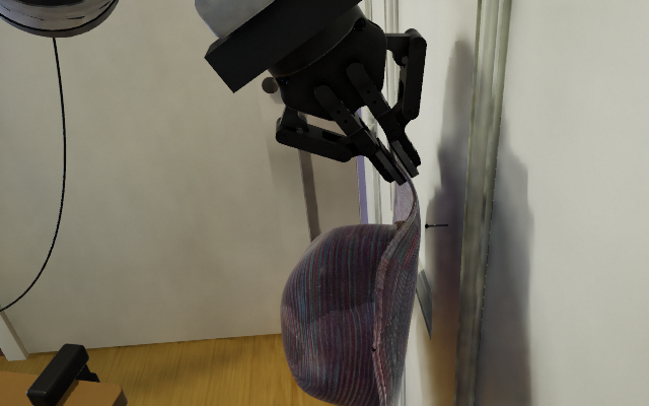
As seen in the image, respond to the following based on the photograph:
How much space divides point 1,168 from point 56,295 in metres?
0.49

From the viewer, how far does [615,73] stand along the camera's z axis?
0.688ft

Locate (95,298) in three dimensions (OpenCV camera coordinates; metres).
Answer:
(-0.779, 0.326, 1.777)

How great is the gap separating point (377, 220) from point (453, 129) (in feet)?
2.10

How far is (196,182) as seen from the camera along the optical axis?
60.65 inches

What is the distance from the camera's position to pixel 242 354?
182.8cm

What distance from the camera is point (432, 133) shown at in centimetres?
55.1

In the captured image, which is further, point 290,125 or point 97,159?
point 97,159

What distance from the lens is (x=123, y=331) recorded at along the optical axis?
186.2cm

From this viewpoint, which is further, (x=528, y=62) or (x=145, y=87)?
(x=145, y=87)

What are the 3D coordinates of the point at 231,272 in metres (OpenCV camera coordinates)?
(-0.307, 0.230, 1.726)

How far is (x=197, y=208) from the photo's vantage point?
5.216 feet

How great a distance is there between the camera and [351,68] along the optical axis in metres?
0.35

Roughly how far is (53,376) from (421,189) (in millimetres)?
530

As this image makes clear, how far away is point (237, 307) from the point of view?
180.9 centimetres

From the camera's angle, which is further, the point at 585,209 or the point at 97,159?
the point at 97,159

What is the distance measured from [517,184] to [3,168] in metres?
1.58
